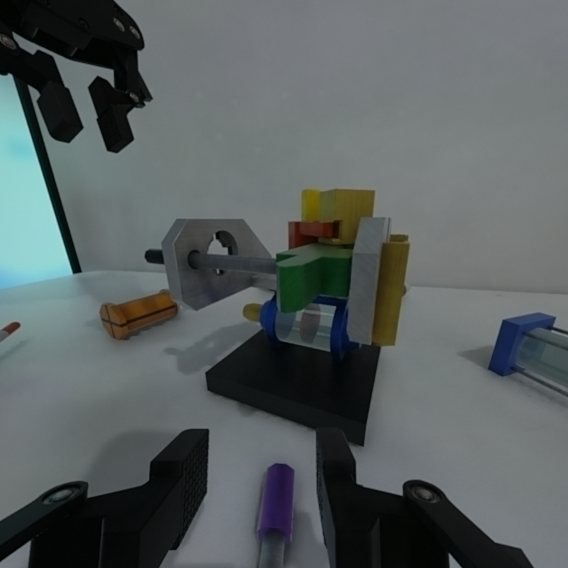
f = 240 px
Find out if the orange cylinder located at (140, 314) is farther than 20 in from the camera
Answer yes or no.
No

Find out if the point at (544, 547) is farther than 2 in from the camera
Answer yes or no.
Yes

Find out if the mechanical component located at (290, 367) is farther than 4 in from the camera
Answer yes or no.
Yes

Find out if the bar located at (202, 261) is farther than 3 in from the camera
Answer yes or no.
Yes

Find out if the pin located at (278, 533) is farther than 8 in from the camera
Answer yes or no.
No

